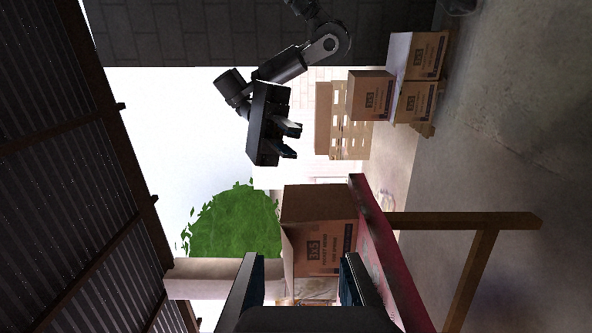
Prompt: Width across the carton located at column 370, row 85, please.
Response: Looks like 1.2 feet.

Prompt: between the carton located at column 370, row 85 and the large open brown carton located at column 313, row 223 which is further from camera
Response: The carton is the more distant one.

